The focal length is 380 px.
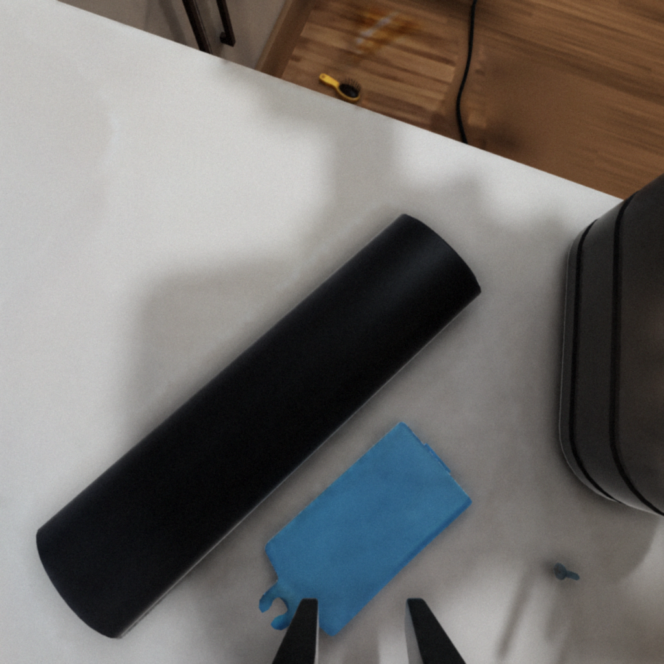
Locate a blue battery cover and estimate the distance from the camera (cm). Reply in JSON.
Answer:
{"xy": [369, 530], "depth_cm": 11.9}

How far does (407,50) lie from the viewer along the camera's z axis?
1006mm

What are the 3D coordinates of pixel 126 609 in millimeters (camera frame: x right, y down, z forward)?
(-57, 76, 105)

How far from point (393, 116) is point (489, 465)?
3.396 ft

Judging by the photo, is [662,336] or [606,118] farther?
[606,118]

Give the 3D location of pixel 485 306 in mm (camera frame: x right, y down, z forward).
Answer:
(55, -9, 136)

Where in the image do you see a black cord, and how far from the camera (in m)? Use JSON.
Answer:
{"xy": [471, 44], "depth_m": 1.002}

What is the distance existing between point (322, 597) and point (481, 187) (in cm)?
15.1

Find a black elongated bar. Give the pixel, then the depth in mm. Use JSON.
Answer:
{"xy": [163, 531], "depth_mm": 107}

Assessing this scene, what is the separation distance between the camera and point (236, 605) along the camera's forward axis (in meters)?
0.116

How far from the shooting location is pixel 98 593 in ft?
0.340

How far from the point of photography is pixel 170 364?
13.0cm

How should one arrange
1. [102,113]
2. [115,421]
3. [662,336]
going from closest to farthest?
[662,336]
[115,421]
[102,113]

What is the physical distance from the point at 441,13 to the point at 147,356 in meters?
1.301

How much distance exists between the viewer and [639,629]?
117mm

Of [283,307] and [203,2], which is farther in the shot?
[203,2]

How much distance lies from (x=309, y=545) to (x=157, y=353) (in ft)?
0.263

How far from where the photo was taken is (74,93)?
150mm

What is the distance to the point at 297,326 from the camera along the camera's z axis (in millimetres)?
120

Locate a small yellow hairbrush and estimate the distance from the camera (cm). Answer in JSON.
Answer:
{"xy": [354, 95], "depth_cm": 95.8}

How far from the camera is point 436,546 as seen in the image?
12.1 centimetres
